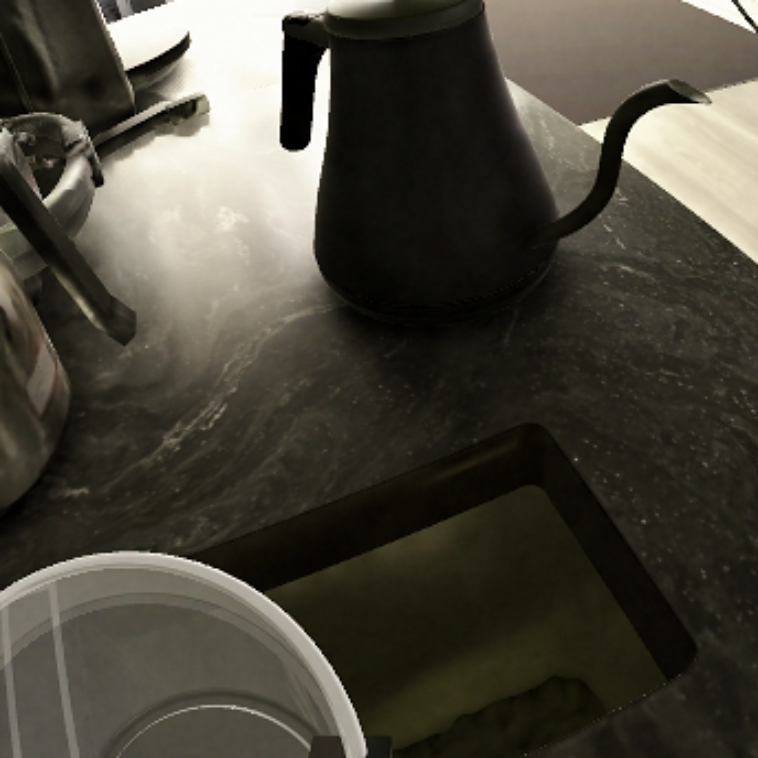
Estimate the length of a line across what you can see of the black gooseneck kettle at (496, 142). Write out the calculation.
Physical size: about 14.6 cm
Edges: (491, 35), (504, 308)
Size in the image = sqrt((504 - 491)^2 + (308 - 35)^2) = 273 px
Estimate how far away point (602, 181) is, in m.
0.325
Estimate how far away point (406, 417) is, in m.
0.358
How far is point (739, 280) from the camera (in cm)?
39.4
